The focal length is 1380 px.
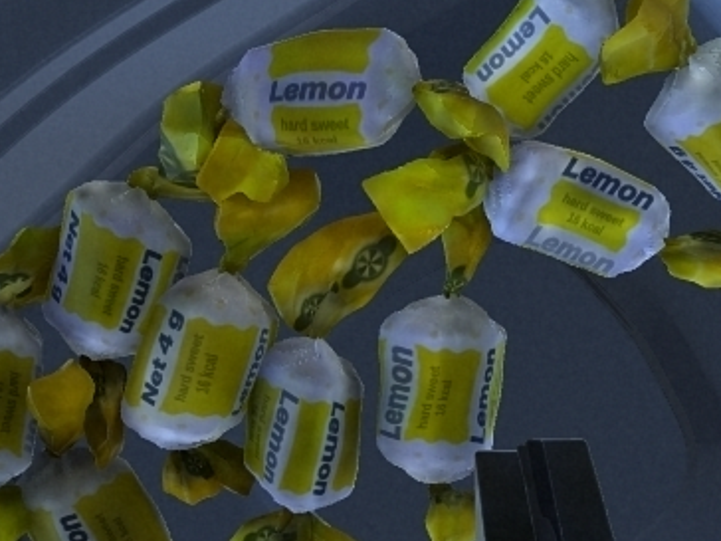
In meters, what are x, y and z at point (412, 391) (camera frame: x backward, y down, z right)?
(-0.188, 0.016, 0.007)

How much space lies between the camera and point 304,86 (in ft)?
0.579

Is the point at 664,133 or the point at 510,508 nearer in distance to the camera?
the point at 510,508

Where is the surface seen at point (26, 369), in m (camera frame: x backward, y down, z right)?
(-0.183, 0.013, -0.044)

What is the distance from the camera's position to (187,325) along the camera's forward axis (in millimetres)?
182

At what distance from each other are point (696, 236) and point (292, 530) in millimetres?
68

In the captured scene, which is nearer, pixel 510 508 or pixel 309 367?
pixel 510 508

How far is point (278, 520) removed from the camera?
192 millimetres

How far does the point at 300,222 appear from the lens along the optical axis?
0.186m

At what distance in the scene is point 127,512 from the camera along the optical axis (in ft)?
0.632

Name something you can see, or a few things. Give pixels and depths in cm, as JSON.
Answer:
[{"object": "sweet", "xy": [440, 361], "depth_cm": 18.6}]

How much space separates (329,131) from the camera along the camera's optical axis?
0.581 ft

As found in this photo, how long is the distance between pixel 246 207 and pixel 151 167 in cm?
1.5

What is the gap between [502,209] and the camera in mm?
177

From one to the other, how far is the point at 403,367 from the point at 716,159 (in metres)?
0.050

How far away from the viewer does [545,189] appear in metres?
0.175
